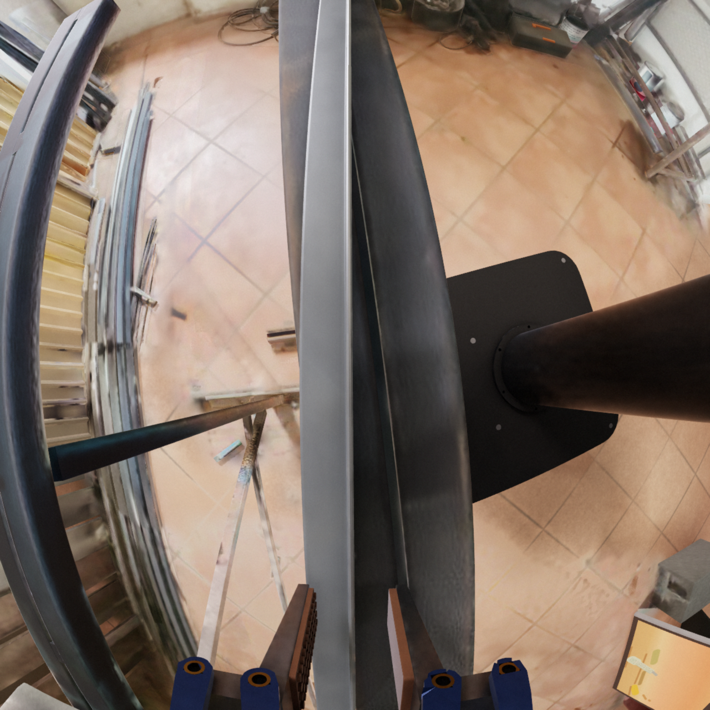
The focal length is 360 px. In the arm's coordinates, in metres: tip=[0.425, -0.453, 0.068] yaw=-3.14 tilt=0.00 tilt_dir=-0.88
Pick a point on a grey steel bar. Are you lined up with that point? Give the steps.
Grey steel bar: at (328, 76)
Going straight down, the gripper lands at: (352, 586)
Offset right in the picture ≈ -0.015 m
Offset up in the picture ≈ 0.257 m
Picture right, in the arm's axes = (cos(yaw), sin(yaw)) = (cos(-3.14), sin(-3.14)) = (-1.000, -0.002)
Picture up, in the arm's axes = (-sin(yaw), cos(yaw)) = (0.002, -1.000)
Move = offset right × picture right + offset up × picture up = -0.015 × (-1.000, -0.002) + 0.257 × (0.002, -1.000) = (0.016, -0.257) m
Target = tip + move = (0.425, -0.453) + (0.016, -0.257) = (0.441, -0.710) m
Length of the move = √(0.016² + (-0.257)²) = 0.257 m
Lined up (within 0.02 m)? 0.257 ≥ 0.02, so no
